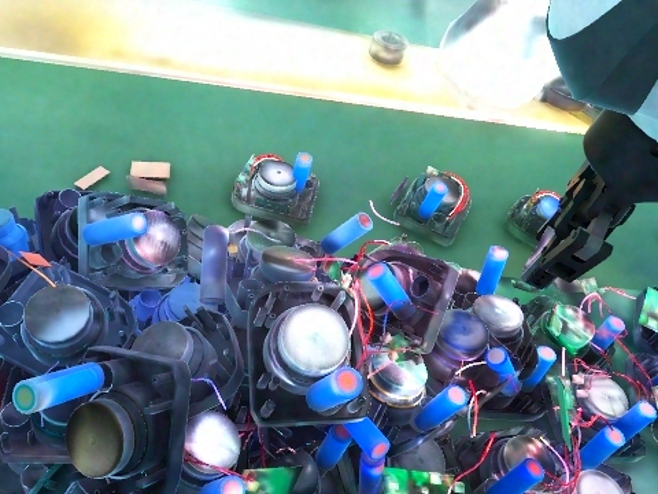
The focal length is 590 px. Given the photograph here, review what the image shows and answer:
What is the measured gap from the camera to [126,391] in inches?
16.47

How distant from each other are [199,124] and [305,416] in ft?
1.882

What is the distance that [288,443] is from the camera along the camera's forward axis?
1.679 ft

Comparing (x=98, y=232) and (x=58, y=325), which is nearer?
(x=58, y=325)

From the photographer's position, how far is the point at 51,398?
0.358 m

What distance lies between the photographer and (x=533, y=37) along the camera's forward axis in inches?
39.05

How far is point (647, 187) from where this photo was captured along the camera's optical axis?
0.385 metres

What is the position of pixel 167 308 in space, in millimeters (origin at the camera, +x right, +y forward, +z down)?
(-154, 556, 58)

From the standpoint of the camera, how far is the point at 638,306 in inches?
31.50

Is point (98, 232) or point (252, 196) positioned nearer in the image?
point (98, 232)

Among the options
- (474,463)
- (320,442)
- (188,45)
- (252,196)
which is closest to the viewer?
(320,442)

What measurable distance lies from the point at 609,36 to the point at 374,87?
854 millimetres

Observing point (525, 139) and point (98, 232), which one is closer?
point (98, 232)

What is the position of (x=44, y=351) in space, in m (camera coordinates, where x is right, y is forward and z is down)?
(-0.227, 0.462, 0.084)

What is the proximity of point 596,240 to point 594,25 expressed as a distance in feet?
0.671

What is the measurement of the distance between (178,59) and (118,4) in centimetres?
20.1

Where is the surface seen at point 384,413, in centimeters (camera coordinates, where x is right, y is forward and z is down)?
(4.9, 52.7, 14.9)

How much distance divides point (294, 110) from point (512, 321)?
522 millimetres

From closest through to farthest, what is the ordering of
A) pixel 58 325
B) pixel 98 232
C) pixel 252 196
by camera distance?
pixel 58 325 < pixel 98 232 < pixel 252 196

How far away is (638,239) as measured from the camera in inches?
36.05

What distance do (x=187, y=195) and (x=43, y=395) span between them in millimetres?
462

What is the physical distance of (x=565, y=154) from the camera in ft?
3.397

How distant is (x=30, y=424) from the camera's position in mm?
469
